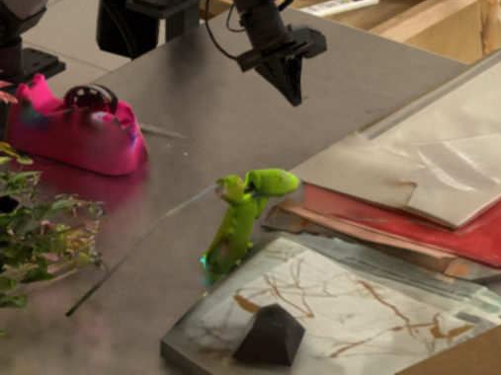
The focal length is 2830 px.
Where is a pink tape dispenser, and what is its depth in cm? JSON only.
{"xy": [56, 121], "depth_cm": 426.2}
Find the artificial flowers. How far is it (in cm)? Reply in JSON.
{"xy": [38, 231], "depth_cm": 395.6}
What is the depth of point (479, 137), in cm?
436.2
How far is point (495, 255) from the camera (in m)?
4.027
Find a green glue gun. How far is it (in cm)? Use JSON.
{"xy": [227, 236], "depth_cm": 396.9}
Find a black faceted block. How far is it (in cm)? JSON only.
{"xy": [276, 339], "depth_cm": 373.9}
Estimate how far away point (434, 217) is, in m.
4.117
